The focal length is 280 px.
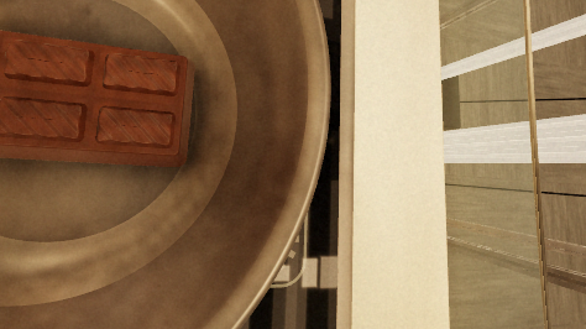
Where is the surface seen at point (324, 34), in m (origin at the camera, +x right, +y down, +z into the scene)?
(0.005, -0.025, 0.051)

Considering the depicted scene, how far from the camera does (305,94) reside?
0.053 meters

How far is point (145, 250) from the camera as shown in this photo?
0.076 metres

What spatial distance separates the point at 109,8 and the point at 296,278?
107 mm

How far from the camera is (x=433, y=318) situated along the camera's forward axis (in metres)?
0.129

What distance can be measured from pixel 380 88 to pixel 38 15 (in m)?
0.123

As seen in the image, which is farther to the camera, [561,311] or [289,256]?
[561,311]

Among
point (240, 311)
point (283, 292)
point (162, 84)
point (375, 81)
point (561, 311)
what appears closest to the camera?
point (240, 311)

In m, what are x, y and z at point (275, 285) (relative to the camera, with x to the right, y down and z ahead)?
(-0.008, 0.038, 0.098)

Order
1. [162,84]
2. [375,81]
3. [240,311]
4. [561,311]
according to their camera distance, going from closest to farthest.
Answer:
[240,311]
[162,84]
[375,81]
[561,311]

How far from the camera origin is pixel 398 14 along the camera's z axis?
0.125m

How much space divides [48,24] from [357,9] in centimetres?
11.4

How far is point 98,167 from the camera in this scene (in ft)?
0.246

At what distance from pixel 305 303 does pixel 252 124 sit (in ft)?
0.213

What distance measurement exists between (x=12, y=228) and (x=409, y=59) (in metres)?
0.153

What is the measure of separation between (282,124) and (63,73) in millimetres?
55

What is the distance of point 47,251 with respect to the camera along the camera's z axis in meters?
0.070

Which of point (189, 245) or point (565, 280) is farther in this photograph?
point (565, 280)

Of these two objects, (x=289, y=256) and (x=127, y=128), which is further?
(x=289, y=256)

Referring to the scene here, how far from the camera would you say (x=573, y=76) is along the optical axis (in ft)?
4.417

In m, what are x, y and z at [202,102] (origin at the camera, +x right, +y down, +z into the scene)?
(-0.031, -0.021, 0.086)

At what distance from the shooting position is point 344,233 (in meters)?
0.108

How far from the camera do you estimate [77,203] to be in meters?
0.073
